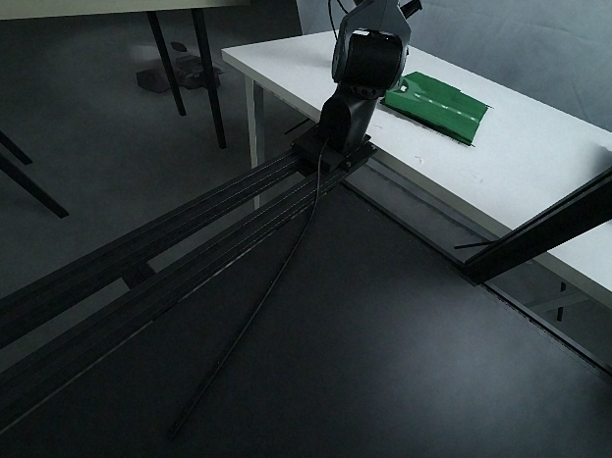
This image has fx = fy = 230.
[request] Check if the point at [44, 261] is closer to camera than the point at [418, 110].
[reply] no
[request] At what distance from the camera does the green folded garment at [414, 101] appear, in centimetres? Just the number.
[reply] 56.5
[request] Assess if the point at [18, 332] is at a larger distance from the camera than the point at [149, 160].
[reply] no
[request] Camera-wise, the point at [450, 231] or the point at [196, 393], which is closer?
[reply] point at [196, 393]
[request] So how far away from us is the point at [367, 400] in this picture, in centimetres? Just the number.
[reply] 23.5
